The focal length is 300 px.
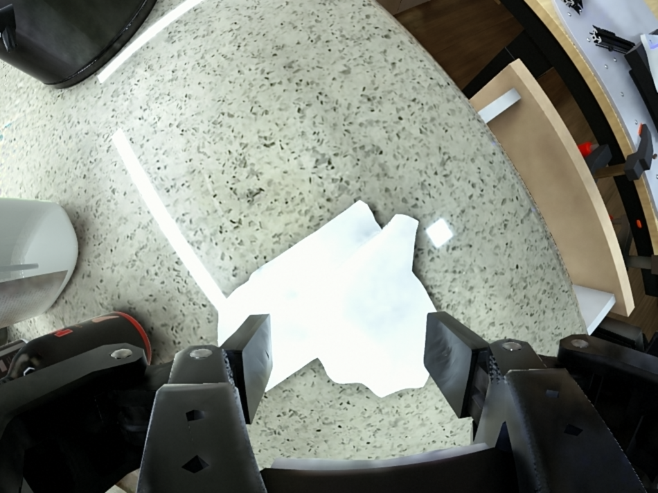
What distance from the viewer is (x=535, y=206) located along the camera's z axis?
0.17m

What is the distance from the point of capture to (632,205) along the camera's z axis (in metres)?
0.27

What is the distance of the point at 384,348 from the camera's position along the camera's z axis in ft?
0.52

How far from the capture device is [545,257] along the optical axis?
17.2cm

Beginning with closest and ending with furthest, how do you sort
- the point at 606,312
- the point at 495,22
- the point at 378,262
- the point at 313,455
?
the point at 378,262
the point at 313,455
the point at 606,312
the point at 495,22

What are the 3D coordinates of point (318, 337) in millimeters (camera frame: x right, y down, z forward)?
(-6, 52, 165)

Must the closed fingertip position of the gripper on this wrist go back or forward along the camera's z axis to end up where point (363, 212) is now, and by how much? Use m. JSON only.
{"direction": "forward", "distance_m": 0.056}

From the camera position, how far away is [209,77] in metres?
0.16

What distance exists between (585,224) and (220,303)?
0.35 meters

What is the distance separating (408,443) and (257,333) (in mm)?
171

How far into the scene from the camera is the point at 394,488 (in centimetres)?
2.5

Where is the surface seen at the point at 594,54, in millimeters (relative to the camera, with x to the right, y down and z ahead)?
(329, -238, 204)

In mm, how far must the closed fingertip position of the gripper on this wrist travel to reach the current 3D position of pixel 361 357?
64

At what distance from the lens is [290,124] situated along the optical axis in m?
0.17

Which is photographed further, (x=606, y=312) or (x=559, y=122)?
(x=606, y=312)

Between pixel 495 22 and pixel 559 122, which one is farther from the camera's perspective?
pixel 495 22

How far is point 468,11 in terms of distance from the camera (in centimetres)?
98.9

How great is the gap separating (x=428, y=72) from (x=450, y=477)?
0.673ft

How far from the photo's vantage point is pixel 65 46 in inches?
4.52

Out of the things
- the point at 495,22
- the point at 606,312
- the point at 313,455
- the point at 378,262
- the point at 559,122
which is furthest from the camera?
the point at 495,22

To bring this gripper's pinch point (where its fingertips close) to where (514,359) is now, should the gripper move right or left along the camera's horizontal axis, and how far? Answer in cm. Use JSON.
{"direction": "right", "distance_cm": 3.0}

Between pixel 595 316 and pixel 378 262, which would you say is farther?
pixel 595 316

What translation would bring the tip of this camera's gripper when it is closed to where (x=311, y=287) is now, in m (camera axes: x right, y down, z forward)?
(-0.017, -0.011, 0.058)

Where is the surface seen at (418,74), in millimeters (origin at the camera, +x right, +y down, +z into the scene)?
(58, -112, 165)

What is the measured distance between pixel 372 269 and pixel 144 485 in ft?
0.47

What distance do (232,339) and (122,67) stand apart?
0.744ft

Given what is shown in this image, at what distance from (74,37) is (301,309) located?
0.809 feet
